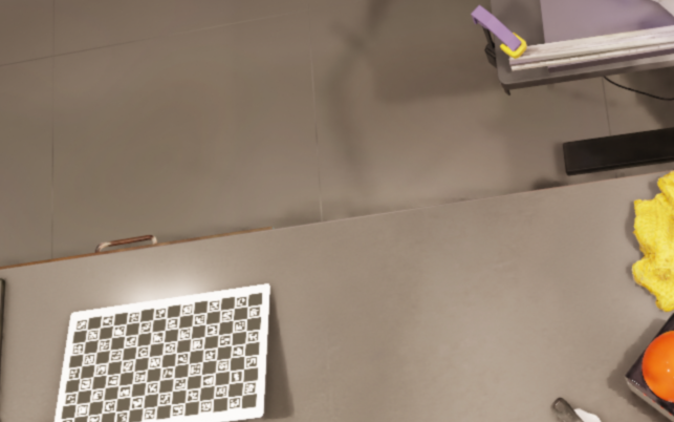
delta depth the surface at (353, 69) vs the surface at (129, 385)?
1.14 m
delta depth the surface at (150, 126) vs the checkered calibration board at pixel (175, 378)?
1.24 m
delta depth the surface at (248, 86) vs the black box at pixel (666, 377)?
1.44 m
